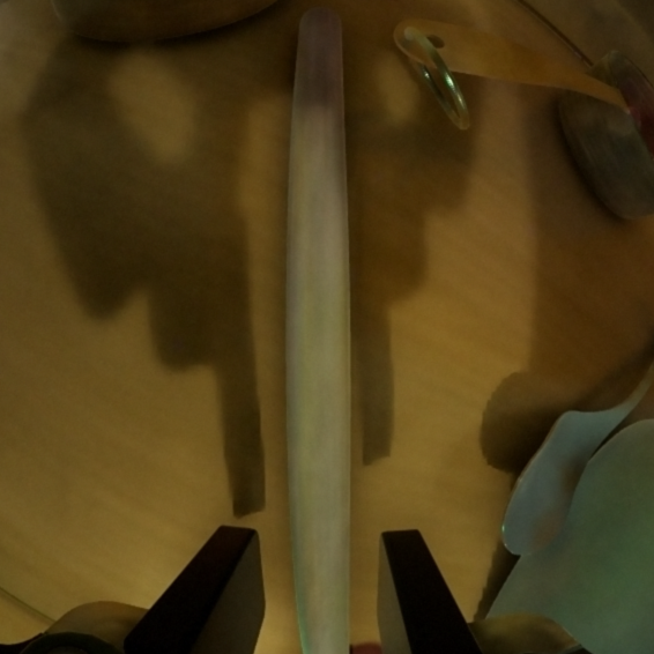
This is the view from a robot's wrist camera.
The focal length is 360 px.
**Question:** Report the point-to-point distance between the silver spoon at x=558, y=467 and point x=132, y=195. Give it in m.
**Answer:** Around 0.139 m.

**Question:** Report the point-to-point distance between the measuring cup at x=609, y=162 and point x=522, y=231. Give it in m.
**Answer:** Around 0.053 m.

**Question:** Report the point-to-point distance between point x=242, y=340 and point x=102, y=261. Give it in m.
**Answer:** Around 0.035 m.

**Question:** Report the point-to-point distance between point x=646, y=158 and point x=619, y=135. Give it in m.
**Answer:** Around 0.012 m.

